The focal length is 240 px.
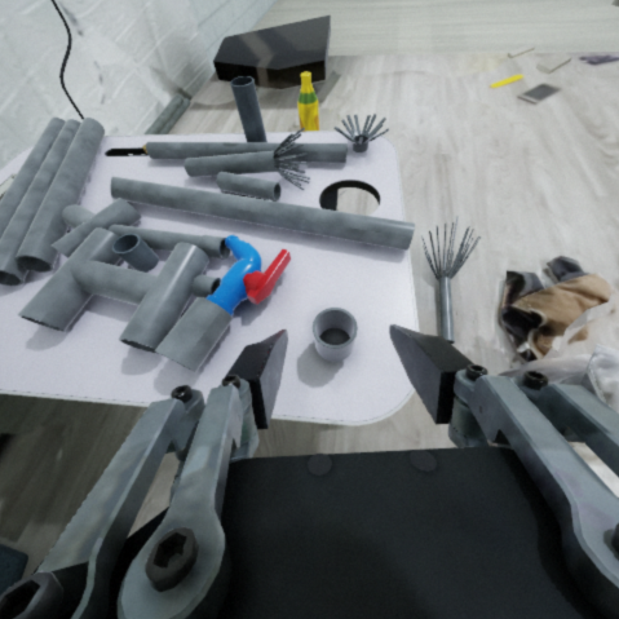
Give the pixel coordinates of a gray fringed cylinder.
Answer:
[243, 167]

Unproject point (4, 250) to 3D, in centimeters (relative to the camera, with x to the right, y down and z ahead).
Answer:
(-31.3, -6.1, 25.9)

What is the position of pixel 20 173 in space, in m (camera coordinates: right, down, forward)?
(-0.375, -0.176, 0.327)

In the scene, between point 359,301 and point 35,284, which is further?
point 35,284

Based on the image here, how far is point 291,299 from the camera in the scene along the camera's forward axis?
230 mm

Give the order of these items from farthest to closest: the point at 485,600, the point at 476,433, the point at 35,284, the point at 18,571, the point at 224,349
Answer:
the point at 18,571, the point at 35,284, the point at 224,349, the point at 476,433, the point at 485,600

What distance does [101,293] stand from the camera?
9.03 inches

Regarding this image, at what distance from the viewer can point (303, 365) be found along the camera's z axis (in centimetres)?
19.8

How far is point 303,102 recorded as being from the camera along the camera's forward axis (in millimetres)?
679

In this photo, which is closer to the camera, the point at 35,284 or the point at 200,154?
the point at 35,284

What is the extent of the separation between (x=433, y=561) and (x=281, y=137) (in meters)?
0.452

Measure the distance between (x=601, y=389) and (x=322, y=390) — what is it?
0.306m

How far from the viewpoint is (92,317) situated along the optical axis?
0.240 metres

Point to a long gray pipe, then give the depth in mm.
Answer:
(376,233), 232 mm

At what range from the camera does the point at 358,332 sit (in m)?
0.207

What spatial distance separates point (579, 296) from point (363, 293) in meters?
0.446

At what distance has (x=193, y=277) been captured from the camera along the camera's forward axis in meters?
0.229

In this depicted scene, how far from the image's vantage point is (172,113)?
90.5 cm
